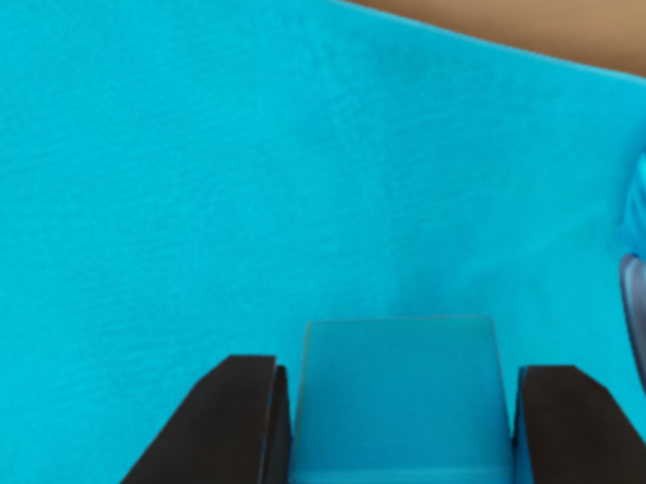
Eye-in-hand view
Estimate, in the real 3D scene, the distance from the spot at pixel (95, 356) to the spot at pixel (630, 217). Reply in plain English. That's roughly 12.1 cm.
Estimate, in the real 3D scene, the distance from the spot at pixel (598, 440) to the spot at pixel (557, 156). Reply in plain English. That's roughly 8.6 cm.
Estimate, in the real 3D scene, the distance from the spot at pixel (51, 394) to the spot at pixel (485, 318). Reply in plain English. That's roughly 11.1 cm.
Which one is less deep in the scene, the spot at pixel (606, 466) or the spot at pixel (557, 156)? Reply in plain English. The spot at pixel (606, 466), by the look of it.
Please compare the spot at pixel (630, 217) and the spot at pixel (598, 440) and say which is nearer to the camera. Reply in plain English. The spot at pixel (598, 440) sits closer.
